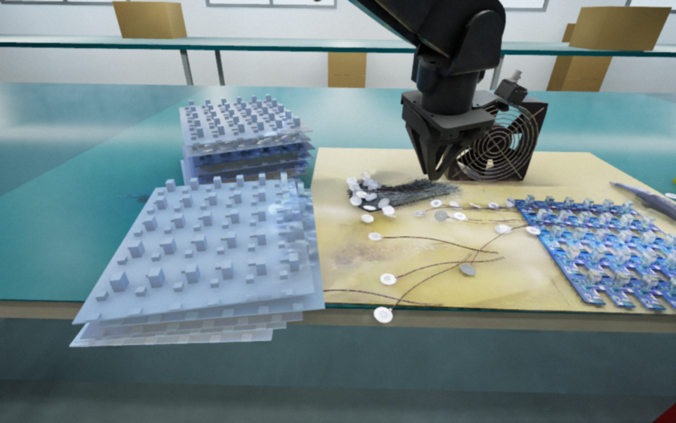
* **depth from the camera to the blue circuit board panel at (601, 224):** 0.396 metres
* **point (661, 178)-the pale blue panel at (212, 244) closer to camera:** The pale blue panel at (212, 244)
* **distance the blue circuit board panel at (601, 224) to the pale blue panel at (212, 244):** 0.439 metres
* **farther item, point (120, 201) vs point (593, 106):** Point (593, 106)
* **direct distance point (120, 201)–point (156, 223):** 0.200 metres
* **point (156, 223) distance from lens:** 0.302 metres
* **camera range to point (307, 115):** 0.839 metres
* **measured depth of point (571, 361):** 1.075 metres
